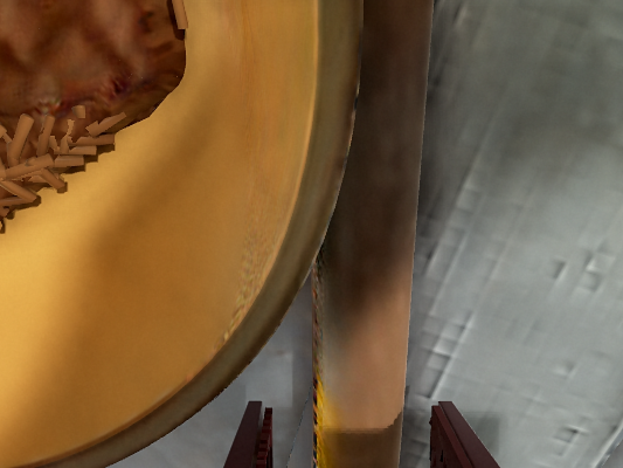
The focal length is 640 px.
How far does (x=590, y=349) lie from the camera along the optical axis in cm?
19.6

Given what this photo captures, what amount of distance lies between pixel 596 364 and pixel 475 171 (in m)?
0.074

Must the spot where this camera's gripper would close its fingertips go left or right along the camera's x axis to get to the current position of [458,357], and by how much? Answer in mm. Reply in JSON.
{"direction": "right", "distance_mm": 35}

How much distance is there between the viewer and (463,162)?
17.6 centimetres

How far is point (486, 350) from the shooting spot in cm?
20.0

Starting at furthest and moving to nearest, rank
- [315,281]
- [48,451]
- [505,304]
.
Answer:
[505,304] → [315,281] → [48,451]

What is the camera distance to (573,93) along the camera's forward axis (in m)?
0.165

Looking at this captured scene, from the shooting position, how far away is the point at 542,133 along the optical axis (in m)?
0.170

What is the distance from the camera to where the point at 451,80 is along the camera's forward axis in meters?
0.167

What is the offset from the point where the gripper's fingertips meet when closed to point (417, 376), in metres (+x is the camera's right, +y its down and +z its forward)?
(0.023, -0.012, 0.027)

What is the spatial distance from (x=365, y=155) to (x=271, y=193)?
33 millimetres

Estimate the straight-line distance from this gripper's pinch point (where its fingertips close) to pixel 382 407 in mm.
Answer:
13

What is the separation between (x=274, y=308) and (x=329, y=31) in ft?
0.172

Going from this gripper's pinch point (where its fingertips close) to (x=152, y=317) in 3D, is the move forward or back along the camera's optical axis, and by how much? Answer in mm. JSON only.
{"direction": "back", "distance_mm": 26}

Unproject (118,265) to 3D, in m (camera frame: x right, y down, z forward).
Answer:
(-0.053, 0.008, 0.176)

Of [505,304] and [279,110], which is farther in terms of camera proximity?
[505,304]

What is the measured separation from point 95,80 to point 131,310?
5.8 centimetres

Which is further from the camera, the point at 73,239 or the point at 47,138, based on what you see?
the point at 73,239

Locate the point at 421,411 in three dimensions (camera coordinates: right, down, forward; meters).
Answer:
(0.036, 0.059, 0.213)

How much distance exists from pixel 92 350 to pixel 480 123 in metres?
0.116

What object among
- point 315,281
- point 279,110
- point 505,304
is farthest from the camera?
point 505,304

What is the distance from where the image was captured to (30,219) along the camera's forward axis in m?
0.191

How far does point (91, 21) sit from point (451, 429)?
0.133 meters

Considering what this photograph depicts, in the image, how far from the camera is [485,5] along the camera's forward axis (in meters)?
0.159

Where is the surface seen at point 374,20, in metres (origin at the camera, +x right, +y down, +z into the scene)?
(0.013, -0.045, 0.136)

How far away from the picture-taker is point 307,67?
4.24 inches

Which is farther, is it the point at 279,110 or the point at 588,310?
the point at 588,310
